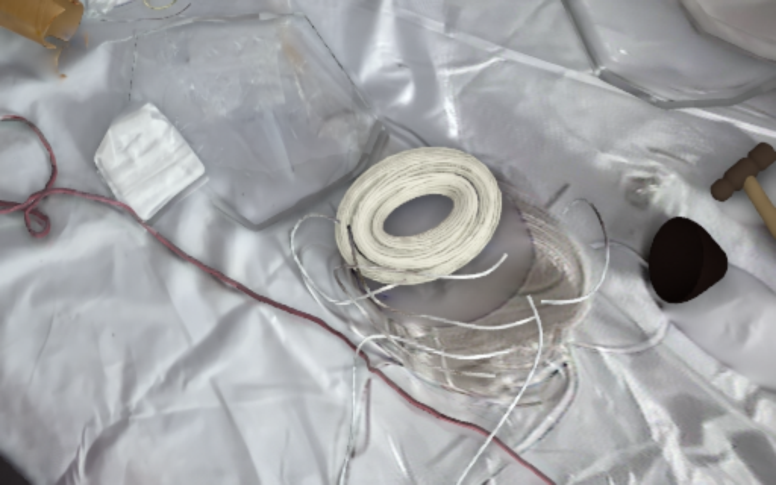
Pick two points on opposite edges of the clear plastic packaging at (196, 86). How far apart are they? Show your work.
Real size ≈ 29.2 cm
Opposite edges: (112, 86), (351, 86)
Size in the image = 351 − 112 = 239 px
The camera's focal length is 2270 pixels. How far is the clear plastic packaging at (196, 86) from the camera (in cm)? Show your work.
Distance from the camera = focal length × real size / size in the image = 2270 × 29.2 / 239 = 277.3 cm
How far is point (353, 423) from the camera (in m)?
2.571
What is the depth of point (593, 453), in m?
2.552
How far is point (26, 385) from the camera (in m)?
2.614
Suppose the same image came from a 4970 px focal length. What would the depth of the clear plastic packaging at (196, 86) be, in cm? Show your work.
Distance from the camera = focal length × real size / size in the image = 4970 × 29.2 / 239 = 607.2 cm
